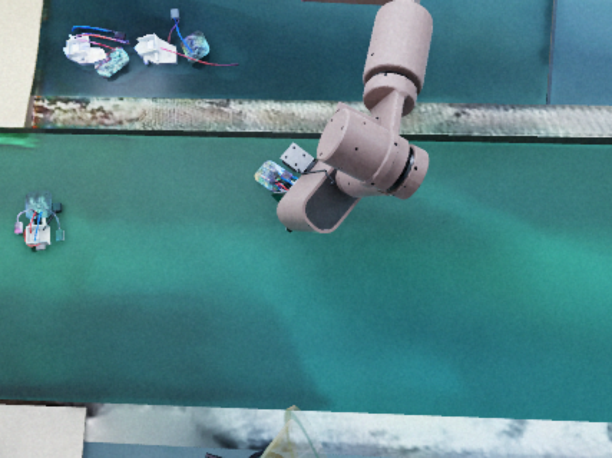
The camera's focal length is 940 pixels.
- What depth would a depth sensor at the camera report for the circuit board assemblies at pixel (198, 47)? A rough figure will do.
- ~138 centimeters
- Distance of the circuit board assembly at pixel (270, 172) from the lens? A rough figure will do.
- ~134 centimeters
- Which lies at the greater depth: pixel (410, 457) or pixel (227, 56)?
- pixel (227, 56)
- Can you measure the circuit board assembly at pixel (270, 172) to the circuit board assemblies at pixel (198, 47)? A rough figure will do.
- ~22 centimeters
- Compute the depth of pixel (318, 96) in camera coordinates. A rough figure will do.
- ~137 centimeters
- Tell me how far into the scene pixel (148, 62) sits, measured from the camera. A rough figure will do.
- ~139 centimeters
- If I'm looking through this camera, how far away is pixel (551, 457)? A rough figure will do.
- ~121 centimeters
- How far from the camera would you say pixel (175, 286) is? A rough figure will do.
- ~129 centimeters
